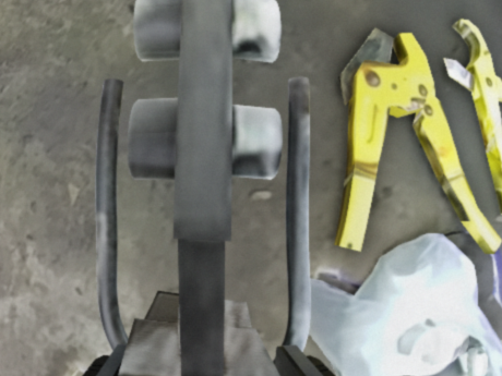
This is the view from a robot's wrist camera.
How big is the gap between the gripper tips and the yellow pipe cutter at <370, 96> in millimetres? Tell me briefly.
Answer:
It measures 271 mm.
